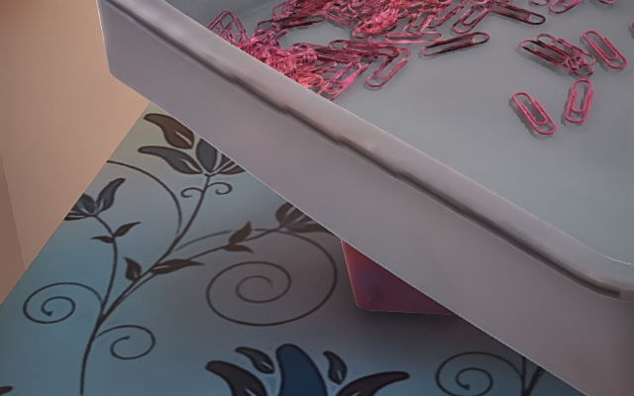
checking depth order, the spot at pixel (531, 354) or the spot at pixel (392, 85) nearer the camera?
the spot at pixel (531, 354)

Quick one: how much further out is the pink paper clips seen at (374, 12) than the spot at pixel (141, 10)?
approx. 9.2 centimetres

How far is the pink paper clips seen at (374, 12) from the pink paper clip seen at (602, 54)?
approx. 9.4 centimetres

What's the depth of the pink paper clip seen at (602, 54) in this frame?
approx. 66.6 centimetres

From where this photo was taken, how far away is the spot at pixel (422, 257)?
approx. 55.0 centimetres

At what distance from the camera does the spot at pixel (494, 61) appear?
approx. 67.0 centimetres

